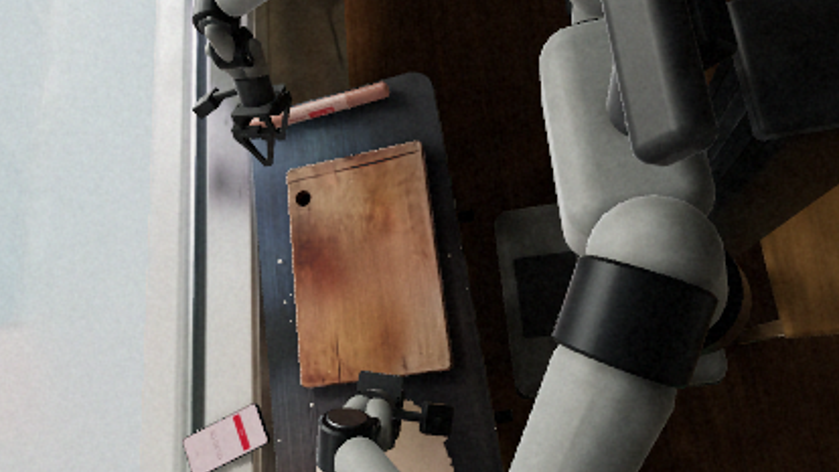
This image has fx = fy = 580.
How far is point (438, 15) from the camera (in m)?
1.903
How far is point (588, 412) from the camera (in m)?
0.349
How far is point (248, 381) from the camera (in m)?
1.039
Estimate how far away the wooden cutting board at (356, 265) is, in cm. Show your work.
True span ≈ 26.3 cm
Opposite edges: (293, 274), (437, 255)
Apparent span = √((437 − 293)² + (274 − 255)²) = 145 px
Depth = focal length × true span / apparent span = 580 × 26.3 / 145 = 105.2 cm
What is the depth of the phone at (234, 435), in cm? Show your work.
True span ≈ 16.0 cm
Opposite edges: (187, 459), (264, 421)
Apparent span = √((264 − 187)² + (459 − 421)²) = 86 px
Depth = focal length × true span / apparent span = 580 × 16.0 / 86 = 107.9 cm
